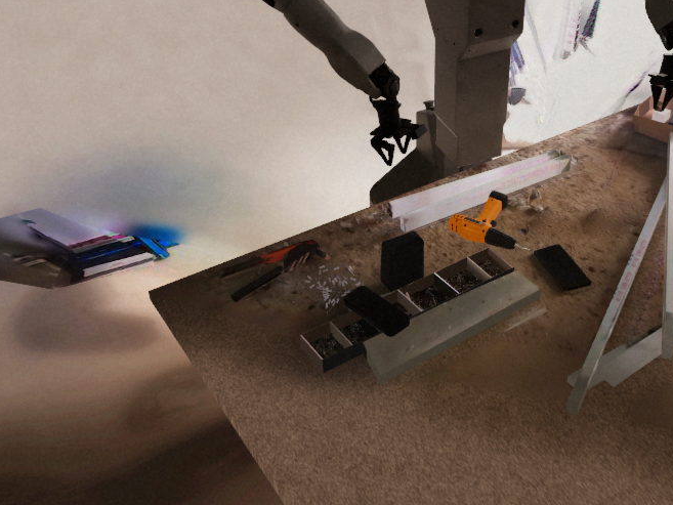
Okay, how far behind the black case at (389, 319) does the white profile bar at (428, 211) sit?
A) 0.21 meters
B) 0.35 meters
B) 0.35 meters
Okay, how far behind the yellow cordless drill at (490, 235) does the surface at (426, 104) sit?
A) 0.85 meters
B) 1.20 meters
A) 0.85 meters
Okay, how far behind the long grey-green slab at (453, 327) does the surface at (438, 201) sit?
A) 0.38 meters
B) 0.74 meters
A) 0.38 meters
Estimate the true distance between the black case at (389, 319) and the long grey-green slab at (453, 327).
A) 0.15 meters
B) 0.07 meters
A) 0.15 meters
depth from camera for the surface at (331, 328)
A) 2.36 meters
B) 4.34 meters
A) 2.36 meters
